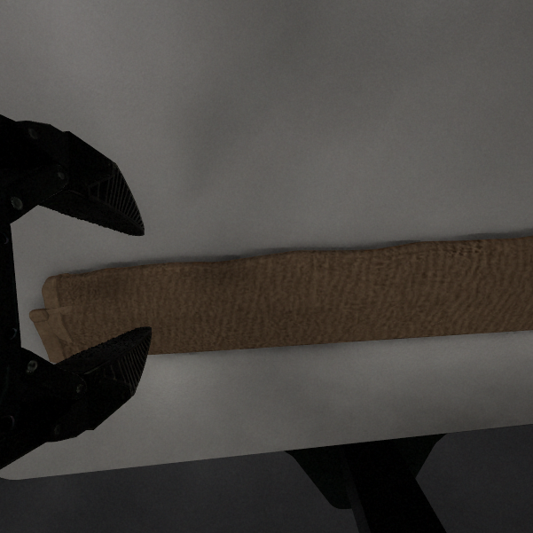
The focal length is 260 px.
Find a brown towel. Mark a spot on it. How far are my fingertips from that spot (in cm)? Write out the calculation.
Where the fingertips would meet: pixel (144, 281), depth ≈ 19.7 cm
Brown towel: pixel (402, 309), depth ≈ 22.5 cm
Ahead = object depth - fingertip depth = 22.5 - 19.7 = 2.8 cm
Right of the fingertips ≈ 20.7 cm
Down from the fingertips ≈ 2.3 cm
Distance = √(ahead² + right² + down²) = √(2.8² + 20.7² + 2.3²) = 21.0 cm
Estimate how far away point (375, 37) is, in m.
0.197
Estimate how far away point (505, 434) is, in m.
1.158
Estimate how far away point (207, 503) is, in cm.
130.5
